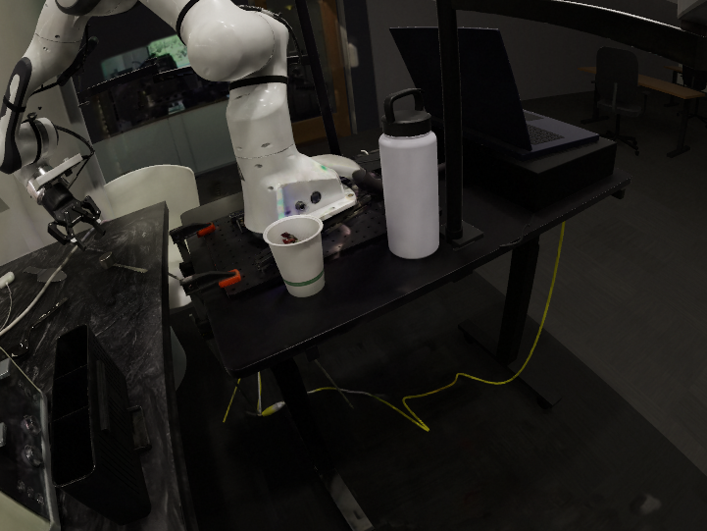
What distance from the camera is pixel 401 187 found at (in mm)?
593

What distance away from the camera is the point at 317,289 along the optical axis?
24.54 inches

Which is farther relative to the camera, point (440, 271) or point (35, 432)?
point (440, 271)

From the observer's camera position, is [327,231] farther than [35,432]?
Yes

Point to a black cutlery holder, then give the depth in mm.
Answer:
[85, 396], 416 mm

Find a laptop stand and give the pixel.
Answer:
(517, 187)

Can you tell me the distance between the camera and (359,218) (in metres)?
0.783

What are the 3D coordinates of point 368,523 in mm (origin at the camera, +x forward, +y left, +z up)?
(1070, -44, -821)

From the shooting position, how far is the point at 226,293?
0.656m

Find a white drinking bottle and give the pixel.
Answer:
(406, 187)

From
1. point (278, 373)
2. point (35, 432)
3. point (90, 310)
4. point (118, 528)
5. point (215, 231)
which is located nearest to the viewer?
point (118, 528)

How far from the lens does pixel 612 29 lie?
23.3cm

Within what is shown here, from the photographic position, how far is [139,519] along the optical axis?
34.2 centimetres

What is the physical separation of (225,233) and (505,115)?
0.634 m

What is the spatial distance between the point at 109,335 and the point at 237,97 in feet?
1.573

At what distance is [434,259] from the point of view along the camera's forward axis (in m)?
0.664

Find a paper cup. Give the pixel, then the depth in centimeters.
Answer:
[303, 257], 57.4 centimeters

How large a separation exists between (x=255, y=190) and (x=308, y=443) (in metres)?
0.797

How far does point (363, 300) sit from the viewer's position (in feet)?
1.972

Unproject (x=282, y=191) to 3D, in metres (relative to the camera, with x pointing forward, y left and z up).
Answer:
(0.663, 0.122, 0.126)

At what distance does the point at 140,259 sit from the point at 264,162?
41.3 centimetres
